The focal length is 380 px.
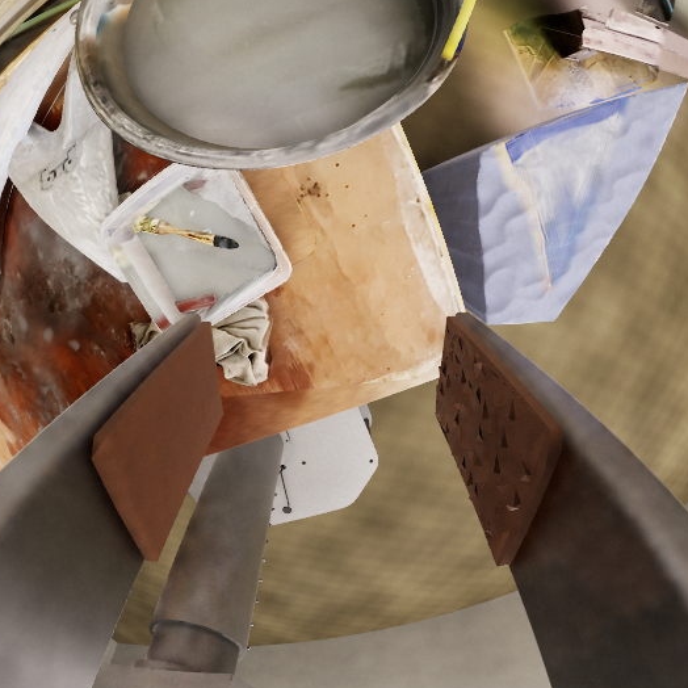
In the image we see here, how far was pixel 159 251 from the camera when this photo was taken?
1.357ft

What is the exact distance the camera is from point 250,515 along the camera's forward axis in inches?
25.06

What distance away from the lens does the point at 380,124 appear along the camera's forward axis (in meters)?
0.223

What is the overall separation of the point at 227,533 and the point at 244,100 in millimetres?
617

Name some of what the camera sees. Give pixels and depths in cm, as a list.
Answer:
- water tub [227, 271]: 42.7 cm
- paint brush [145, 222]: 39.5 cm

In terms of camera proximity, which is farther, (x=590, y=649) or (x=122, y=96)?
(x=122, y=96)

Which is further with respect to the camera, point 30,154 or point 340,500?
point 340,500

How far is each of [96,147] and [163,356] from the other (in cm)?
42.6

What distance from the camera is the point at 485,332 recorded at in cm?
7.0

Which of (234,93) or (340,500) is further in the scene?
(340,500)

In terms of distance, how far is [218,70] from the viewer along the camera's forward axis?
23.6 centimetres

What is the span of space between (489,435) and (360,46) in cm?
30.2

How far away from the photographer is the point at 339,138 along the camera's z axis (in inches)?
8.93

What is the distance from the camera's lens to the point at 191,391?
6.8 centimetres

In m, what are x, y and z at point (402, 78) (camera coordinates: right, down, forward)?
(0.048, -0.206, 0.244)

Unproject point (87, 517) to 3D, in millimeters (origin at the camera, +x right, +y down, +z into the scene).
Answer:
(-31, 21, 35)

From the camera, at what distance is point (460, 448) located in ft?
0.235

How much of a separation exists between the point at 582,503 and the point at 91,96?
1.099ft
